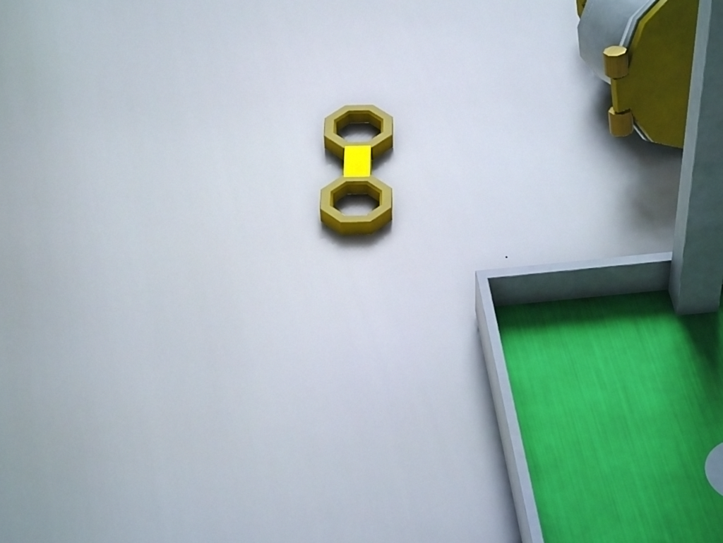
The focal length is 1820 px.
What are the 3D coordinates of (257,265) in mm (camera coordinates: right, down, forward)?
(-41, -2, 719)

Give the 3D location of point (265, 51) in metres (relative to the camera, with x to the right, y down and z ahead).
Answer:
(-0.043, -0.099, 0.821)

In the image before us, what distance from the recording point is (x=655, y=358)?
0.664 meters

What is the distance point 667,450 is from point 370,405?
108 millimetres

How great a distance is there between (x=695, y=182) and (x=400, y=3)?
0.249 meters

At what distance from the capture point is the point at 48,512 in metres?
0.632

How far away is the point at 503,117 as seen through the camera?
780mm

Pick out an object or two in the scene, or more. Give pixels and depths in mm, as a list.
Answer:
- yellow linked rings (358, 164): 750 mm

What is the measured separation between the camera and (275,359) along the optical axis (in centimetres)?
68.1

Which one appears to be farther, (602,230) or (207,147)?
(207,147)

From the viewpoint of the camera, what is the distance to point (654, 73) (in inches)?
28.73

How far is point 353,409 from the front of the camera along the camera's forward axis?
2.171 feet

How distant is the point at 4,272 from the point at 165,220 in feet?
0.223

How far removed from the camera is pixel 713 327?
67.4cm

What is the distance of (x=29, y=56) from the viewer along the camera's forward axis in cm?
82.5

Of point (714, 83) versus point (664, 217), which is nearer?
point (714, 83)

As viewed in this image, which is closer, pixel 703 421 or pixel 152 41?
pixel 703 421

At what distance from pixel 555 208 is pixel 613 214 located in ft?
0.077
